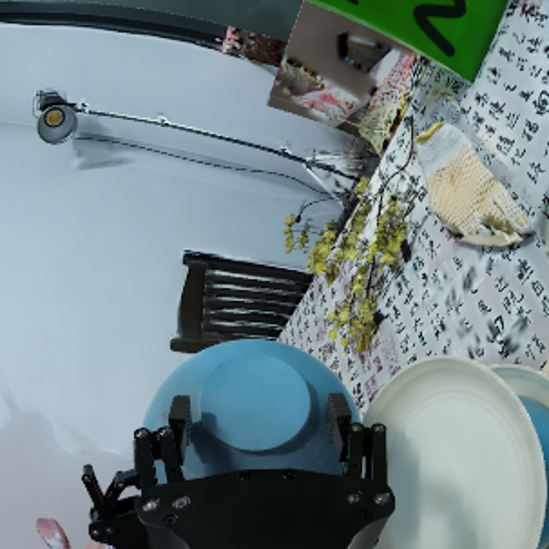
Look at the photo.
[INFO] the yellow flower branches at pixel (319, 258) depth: 49.1 cm
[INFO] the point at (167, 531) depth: 9.3 cm
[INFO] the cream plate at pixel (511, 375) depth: 25.3 cm
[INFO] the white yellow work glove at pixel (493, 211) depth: 30.7 cm
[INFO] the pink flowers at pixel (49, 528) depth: 38.5 cm
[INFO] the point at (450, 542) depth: 18.7 cm
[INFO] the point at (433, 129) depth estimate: 38.5 cm
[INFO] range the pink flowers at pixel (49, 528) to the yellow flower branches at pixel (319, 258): 57.6 cm
